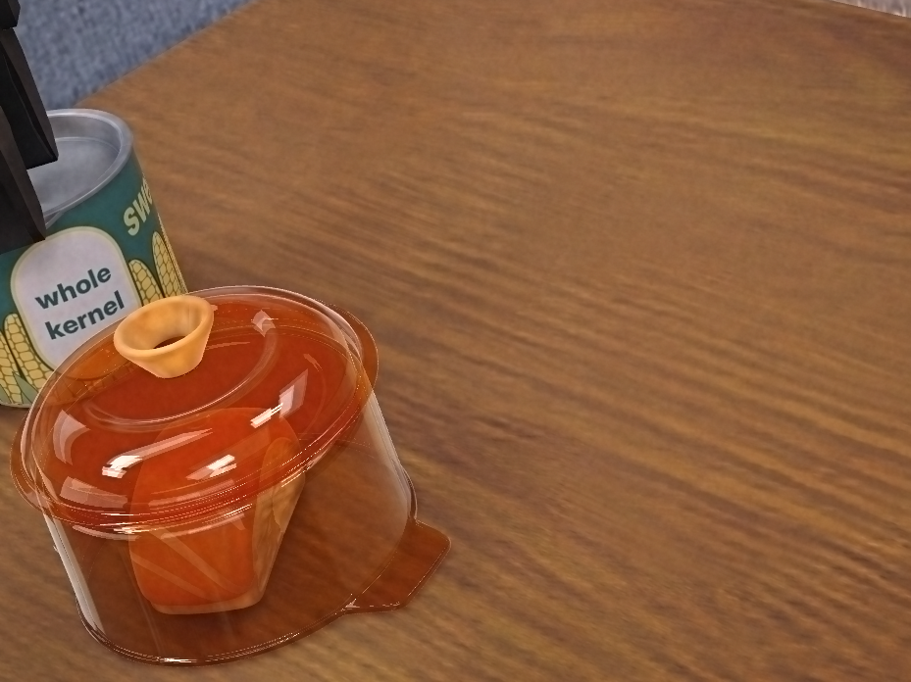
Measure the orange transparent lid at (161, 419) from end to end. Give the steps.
Actual size ≈ 8.7 cm
Edge pixels: (18, 491), (359, 320)
Size in the image = √((359 - 18)² + (491 - 320)²) = 381 px
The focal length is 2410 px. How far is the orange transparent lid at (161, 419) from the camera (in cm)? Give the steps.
Depth = focal length × actual size / size in the image = 2410 × 8.7 / 381 = 55.0 cm
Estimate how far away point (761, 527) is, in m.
0.534
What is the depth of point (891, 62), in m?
0.697
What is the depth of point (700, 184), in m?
0.666
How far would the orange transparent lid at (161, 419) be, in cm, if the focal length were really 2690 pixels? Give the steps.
Depth = focal length × actual size / size in the image = 2690 × 8.7 / 381 = 61.4 cm
